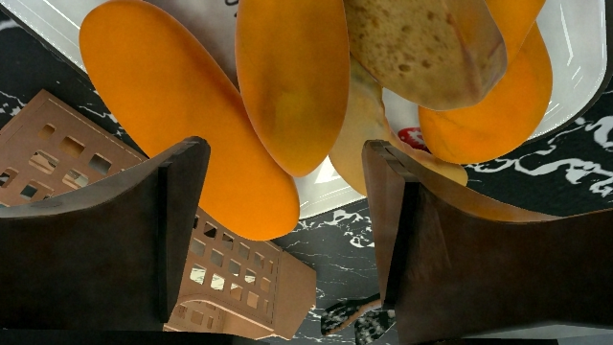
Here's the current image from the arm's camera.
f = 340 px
**Point x=112, y=203 closer than the pointed bread roll at pixel x=281, y=54?**
yes

**Point x=428, y=1 closer than point x=364, y=81?**
yes

**Point x=84, y=125 closer than point x=511, y=208?**
no

**Point x=351, y=179 closer than point x=154, y=196?**
no

